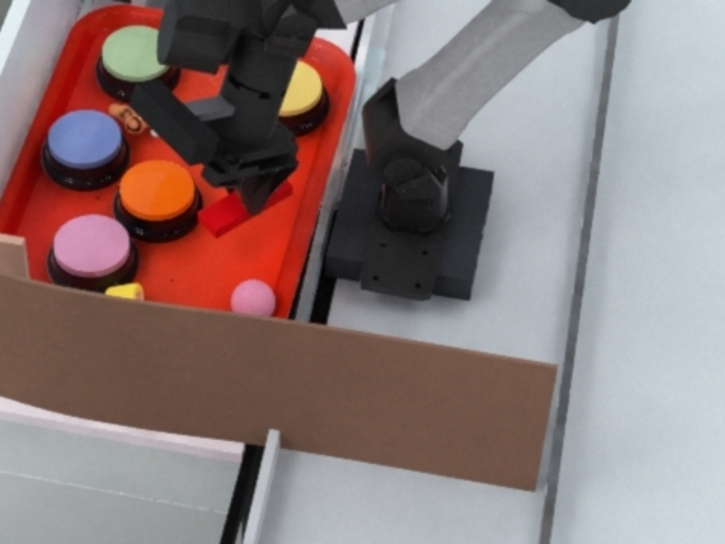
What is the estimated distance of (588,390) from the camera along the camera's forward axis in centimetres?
206.2

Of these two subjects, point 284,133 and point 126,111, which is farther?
point 126,111

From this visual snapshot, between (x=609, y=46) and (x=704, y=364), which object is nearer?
(x=704, y=364)

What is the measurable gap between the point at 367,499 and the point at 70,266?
351 millimetres

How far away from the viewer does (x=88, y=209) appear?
2144mm

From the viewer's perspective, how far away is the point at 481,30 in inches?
76.87

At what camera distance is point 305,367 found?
6.257 feet

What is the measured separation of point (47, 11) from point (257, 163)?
34.9 cm

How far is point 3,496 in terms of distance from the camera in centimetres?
214.4

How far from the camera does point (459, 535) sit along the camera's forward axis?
77.08 inches

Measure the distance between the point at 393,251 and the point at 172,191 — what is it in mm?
216

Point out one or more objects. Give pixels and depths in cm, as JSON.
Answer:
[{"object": "red rectangular block", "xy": [219, 213], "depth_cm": 206.6}, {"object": "blue button", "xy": [80, 150], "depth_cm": 214.1}, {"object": "orange button", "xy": [175, 200], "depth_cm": 210.7}]

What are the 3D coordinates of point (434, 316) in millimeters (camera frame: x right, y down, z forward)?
(68, 42, 2109)

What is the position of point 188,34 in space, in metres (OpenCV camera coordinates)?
(-0.149, -0.203, 1.902)

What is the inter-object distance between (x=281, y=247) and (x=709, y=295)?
41.0 centimetres

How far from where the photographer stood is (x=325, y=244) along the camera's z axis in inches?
84.66

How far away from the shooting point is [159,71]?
7.277 feet
